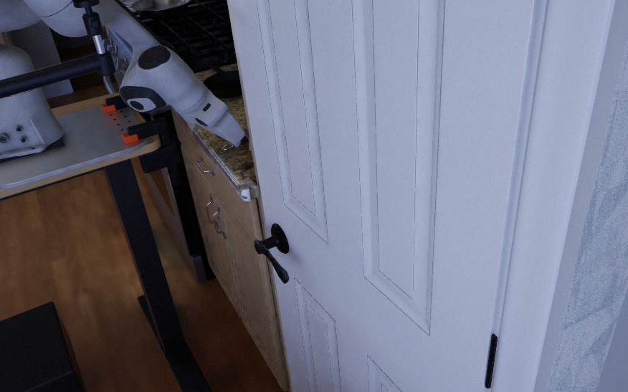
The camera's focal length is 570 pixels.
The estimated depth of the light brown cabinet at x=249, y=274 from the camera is 1.68 m.
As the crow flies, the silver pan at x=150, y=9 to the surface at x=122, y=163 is 1.13 m.
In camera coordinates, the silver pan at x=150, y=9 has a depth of 2.45 m.
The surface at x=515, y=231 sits 0.56 m from the camera.
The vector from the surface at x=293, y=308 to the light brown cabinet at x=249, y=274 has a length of 0.45 m.
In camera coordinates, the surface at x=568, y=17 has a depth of 0.42 m.
